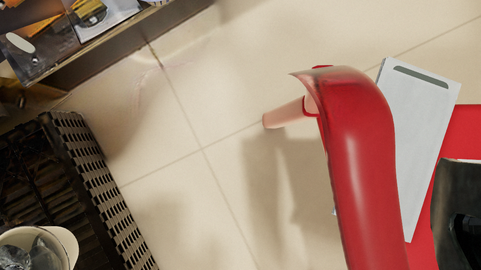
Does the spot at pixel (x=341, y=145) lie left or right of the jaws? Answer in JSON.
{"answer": "right"}
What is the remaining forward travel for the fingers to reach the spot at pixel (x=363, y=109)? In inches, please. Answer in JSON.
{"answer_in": 9.5}
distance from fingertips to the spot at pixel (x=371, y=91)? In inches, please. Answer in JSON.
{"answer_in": 11.7}
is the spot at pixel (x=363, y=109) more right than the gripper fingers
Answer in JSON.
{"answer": true}
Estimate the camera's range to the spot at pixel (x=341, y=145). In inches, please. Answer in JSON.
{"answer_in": 13.4}
